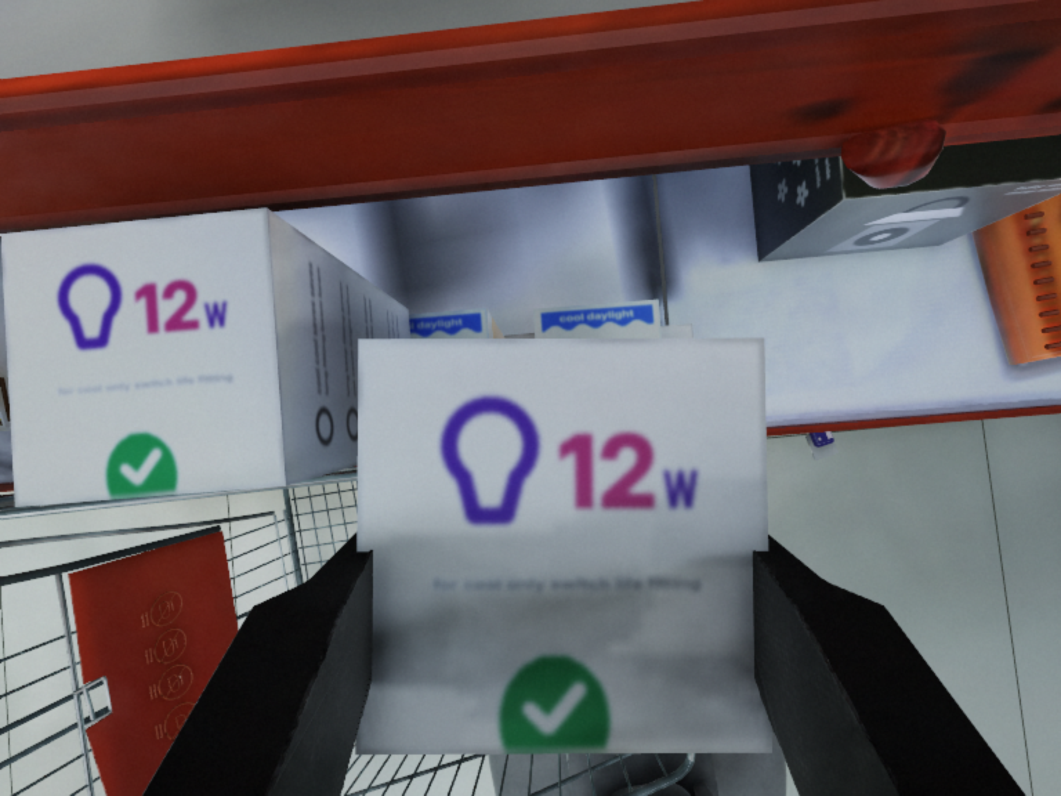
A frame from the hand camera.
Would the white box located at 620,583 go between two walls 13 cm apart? Yes
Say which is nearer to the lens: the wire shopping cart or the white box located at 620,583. white box
